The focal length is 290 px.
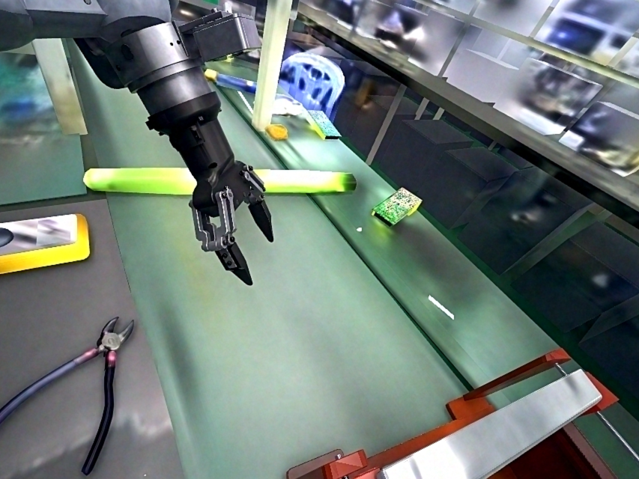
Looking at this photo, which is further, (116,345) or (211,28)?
(116,345)

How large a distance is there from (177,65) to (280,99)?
887mm

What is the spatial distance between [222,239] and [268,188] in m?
0.419

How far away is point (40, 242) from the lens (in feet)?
1.289

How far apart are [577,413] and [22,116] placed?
1082mm

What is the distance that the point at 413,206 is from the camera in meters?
0.793

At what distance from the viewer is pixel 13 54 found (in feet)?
2.583

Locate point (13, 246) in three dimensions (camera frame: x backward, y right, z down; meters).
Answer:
(-0.379, -0.431, 0.009)

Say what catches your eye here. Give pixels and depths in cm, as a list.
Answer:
- red rack (524, 435): 26.1 cm
- lime green bar (146, 178): 54.7 cm
- circuit board (323, 130): 99.2 cm

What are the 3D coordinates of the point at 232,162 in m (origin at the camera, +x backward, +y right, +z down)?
(-0.304, -0.096, -0.083)

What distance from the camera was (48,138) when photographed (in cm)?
59.3

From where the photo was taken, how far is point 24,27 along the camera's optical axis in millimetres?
178

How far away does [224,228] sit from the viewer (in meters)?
0.270

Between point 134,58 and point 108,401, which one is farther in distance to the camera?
point 108,401

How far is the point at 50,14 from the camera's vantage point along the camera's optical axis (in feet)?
0.596

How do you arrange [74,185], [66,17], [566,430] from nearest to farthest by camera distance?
[66,17], [566,430], [74,185]

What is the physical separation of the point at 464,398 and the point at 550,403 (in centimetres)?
19.0

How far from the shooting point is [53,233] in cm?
40.9
